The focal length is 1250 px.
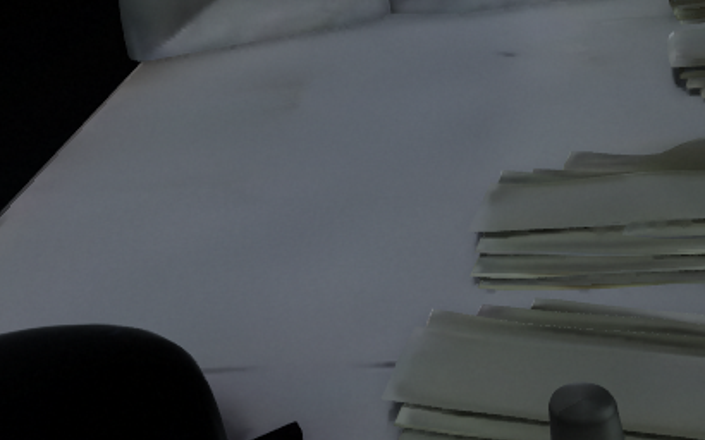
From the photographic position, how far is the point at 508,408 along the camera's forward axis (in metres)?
0.71

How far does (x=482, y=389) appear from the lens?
0.73 m

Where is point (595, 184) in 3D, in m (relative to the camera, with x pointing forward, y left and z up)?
(0.924, -0.175, 0.027)

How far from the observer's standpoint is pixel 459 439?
0.70 m

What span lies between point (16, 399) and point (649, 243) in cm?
43.6

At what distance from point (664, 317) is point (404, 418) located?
180 millimetres

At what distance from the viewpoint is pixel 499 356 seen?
0.76m

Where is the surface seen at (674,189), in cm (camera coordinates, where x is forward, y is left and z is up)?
(90.0, -22.5, 2.2)

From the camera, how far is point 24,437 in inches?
23.99

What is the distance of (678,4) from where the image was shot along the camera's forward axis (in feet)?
4.15

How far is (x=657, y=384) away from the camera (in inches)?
27.88

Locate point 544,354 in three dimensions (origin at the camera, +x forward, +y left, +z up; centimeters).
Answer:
(75.1, -11.1, -7.8)

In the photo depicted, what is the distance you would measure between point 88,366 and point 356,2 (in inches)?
33.35

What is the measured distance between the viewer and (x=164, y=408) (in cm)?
63.7

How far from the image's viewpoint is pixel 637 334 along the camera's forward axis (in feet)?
2.48
